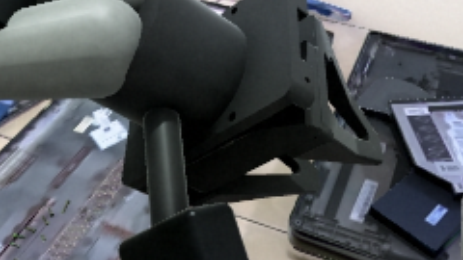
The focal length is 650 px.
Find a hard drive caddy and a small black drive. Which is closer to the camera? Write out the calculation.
Hard drive caddy: at (438, 137), depth ≈ 63.9 cm
Small black drive: at (429, 232), depth ≈ 55.7 cm
Compare the depths: 55.7 < 63.9
Answer: small black drive
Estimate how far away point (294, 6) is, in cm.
26.1
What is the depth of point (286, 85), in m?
0.234
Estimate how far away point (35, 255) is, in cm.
57.7
